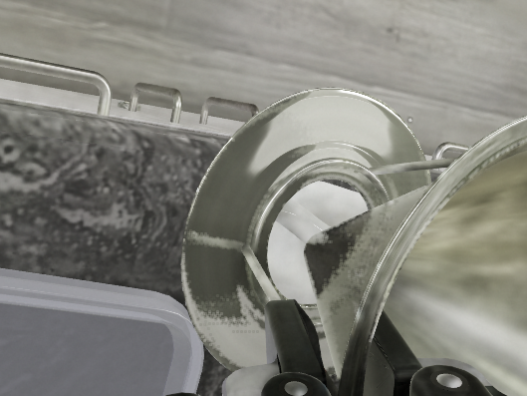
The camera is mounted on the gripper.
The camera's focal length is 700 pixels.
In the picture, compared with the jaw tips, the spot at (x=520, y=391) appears lower.
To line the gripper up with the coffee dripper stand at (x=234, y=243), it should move 1.7 cm left and 0.7 cm up.
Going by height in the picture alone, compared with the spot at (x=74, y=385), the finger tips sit higher.
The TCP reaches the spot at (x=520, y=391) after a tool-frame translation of 6.0 cm right, 2.6 cm down and 1.7 cm forward.
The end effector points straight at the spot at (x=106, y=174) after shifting 6.6 cm left and 0.5 cm up.
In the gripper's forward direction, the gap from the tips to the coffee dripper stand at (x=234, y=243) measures 4.7 cm.
